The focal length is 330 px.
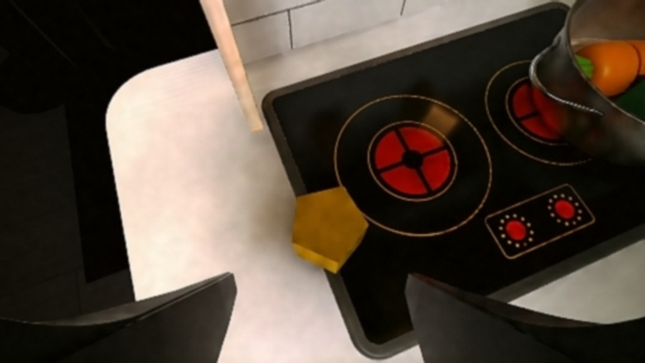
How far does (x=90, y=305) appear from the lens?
718mm

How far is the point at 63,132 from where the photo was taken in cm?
88.4

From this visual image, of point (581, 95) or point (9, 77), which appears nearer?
point (581, 95)

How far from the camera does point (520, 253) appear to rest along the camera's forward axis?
8.03 inches

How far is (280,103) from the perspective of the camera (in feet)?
0.810

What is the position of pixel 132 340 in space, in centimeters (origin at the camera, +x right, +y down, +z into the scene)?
(-3.7, 3.1, 6.5)

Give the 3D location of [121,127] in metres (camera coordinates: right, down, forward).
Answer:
(-0.148, -0.039, 0.244)

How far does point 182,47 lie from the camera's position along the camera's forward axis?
3.248 ft

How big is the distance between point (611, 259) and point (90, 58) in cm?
122.5

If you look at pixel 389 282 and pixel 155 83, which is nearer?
pixel 389 282

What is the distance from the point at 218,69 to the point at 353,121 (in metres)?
0.117

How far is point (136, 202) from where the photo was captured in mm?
221

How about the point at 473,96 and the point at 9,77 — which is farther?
the point at 9,77

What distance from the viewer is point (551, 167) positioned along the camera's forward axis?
0.744 feet

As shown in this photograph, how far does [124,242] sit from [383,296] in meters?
0.757

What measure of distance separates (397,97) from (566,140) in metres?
0.117

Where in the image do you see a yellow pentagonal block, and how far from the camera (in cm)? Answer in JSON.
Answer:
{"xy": [318, 214], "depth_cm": 17.2}

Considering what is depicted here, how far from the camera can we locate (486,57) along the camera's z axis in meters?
0.264
